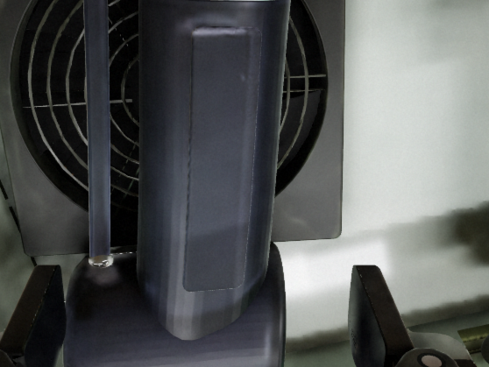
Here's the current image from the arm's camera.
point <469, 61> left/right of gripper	Right
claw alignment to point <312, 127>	Right: 4.0cm, up: 1.8cm
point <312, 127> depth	25.8cm
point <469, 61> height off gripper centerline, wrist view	Up: 4.3cm
